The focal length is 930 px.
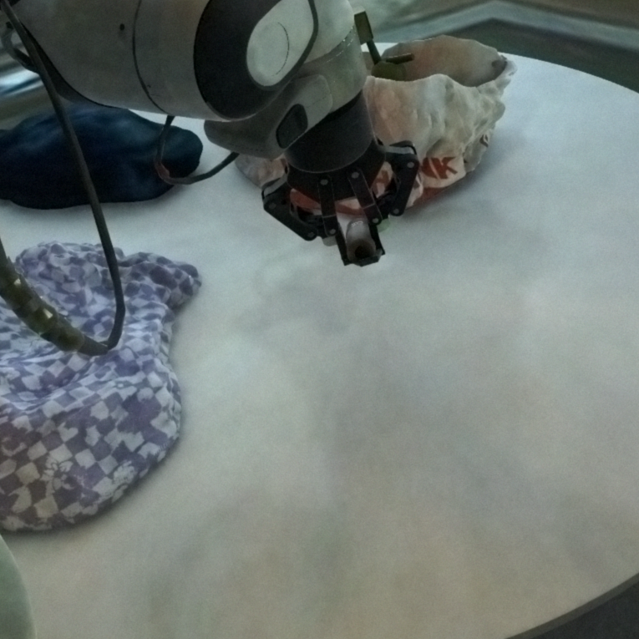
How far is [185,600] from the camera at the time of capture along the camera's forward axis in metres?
0.671

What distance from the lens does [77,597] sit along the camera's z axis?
683mm

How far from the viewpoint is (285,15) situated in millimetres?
566

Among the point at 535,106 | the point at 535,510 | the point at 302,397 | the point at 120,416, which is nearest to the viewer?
the point at 535,510

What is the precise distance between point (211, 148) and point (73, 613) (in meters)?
0.666

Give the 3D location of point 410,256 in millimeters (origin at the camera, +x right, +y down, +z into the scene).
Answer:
(94, -66, 959)

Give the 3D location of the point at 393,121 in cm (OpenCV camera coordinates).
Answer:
(7.9, -21.2, 99.6)

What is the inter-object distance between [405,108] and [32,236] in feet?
1.471

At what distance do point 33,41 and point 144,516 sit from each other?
36.5cm

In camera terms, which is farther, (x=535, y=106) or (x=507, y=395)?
(x=535, y=106)

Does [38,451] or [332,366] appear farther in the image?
[332,366]

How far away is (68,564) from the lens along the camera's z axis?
70.7 centimetres

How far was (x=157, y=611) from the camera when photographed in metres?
0.666

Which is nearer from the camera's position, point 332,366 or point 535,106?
point 332,366

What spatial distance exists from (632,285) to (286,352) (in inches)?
13.22

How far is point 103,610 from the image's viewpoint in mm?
672

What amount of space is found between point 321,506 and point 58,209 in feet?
1.859

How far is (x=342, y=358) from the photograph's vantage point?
0.850m

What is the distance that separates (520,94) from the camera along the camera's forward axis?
1.198 m

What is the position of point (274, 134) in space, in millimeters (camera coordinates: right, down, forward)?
(-31, -128, 641)

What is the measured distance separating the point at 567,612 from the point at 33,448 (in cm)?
42.2

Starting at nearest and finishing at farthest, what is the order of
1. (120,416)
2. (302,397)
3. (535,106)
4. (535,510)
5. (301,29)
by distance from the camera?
(301,29) < (535,510) < (120,416) < (302,397) < (535,106)

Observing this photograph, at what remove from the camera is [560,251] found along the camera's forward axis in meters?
0.936
